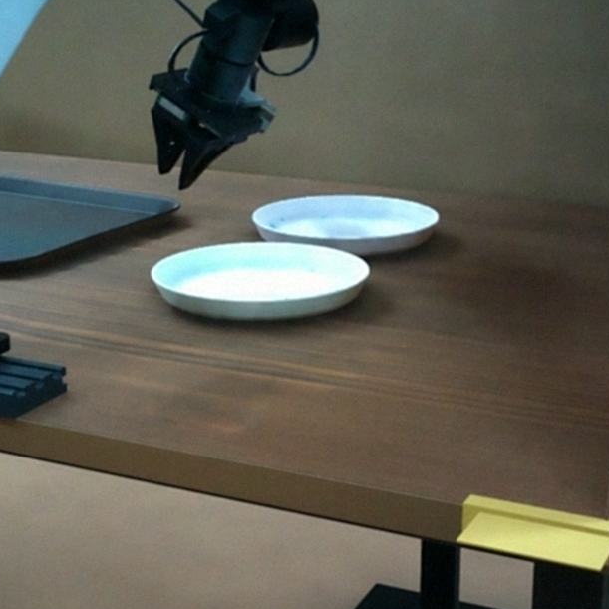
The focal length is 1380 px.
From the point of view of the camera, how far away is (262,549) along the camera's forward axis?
7.902 ft

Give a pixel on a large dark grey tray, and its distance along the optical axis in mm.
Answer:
(66,217), 1475 mm

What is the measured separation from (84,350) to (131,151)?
0.765m

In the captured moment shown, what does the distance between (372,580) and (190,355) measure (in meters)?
1.340

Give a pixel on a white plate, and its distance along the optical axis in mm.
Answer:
(273, 295), 1170 mm

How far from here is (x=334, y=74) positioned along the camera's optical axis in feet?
5.349

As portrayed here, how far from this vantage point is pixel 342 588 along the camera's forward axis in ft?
7.459

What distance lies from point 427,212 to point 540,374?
43.3cm

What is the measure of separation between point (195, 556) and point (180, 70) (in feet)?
3.969

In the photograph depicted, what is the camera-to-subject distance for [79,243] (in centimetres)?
131.9

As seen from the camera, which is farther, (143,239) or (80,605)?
(80,605)

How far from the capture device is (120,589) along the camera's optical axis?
7.456 feet

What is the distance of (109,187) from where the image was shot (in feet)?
5.366

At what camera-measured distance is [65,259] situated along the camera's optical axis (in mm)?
1316

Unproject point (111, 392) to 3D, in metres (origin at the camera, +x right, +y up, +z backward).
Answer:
(-0.136, -0.061, -0.966)

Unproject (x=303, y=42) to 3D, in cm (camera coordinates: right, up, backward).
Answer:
(-0.1, 26.2, -137.8)

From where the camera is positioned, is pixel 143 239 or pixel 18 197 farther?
pixel 18 197

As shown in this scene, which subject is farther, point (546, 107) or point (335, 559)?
point (335, 559)

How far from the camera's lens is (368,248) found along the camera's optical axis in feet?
4.257
